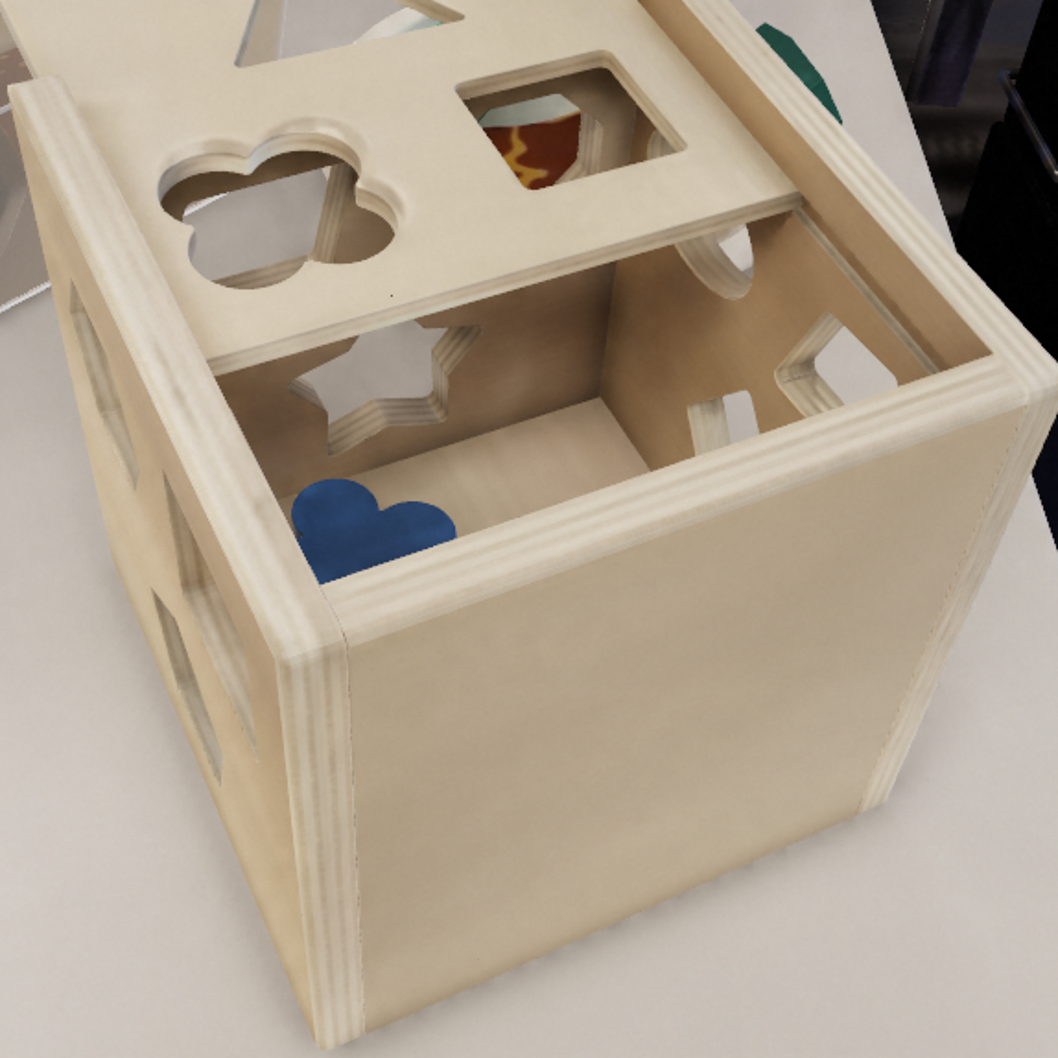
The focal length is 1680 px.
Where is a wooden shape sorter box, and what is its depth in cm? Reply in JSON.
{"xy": [668, 653], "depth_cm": 28.2}
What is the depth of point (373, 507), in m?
0.361
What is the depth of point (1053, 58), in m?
0.708
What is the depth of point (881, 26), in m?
1.891
